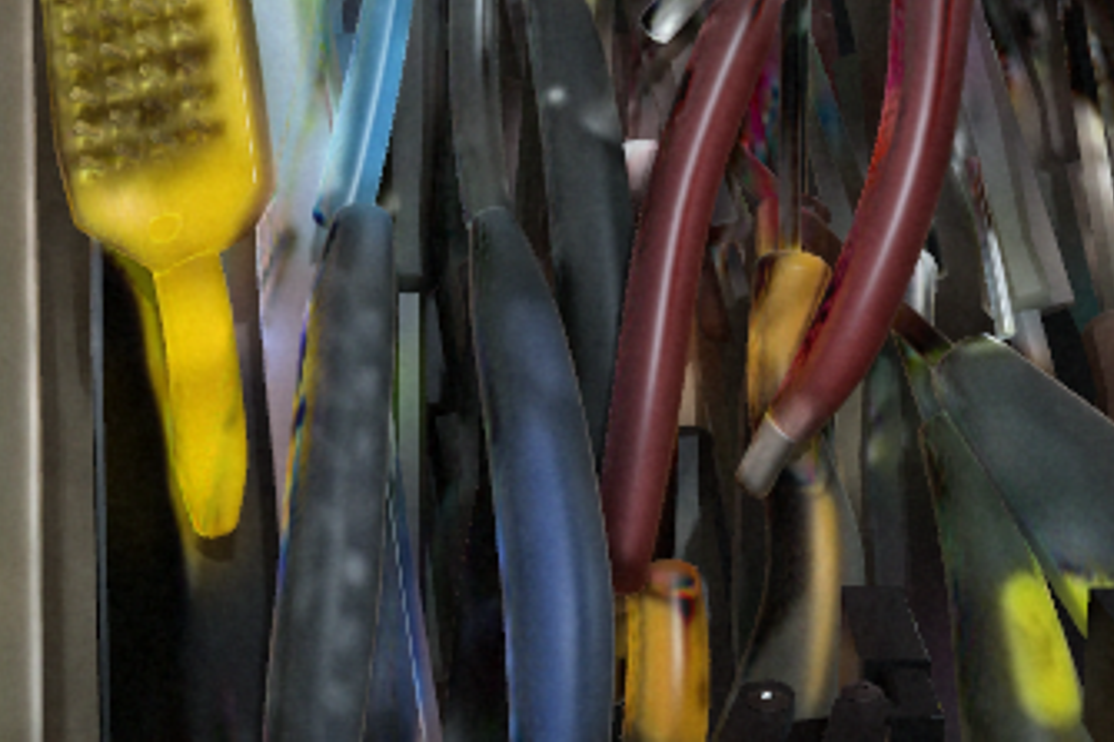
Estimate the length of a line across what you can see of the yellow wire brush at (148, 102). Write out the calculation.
True size ≈ 4.5 cm
Opposite edges: (53, 116), (265, 87)
Size in pixels = √((265 − 53)² + (116 − 87)²) = 214 px
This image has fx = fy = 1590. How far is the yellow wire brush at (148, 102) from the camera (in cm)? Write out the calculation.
Depth = focal length × true size ÷ size in pixels = 1590 × 4.5 ÷ 214 = 33.4 cm
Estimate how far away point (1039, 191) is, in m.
0.307
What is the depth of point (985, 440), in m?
0.263
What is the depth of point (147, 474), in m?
0.325
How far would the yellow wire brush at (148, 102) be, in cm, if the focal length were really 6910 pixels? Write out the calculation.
Depth = focal length × true size ÷ size in pixels = 6910 × 4.5 ÷ 214 = 145.3 cm
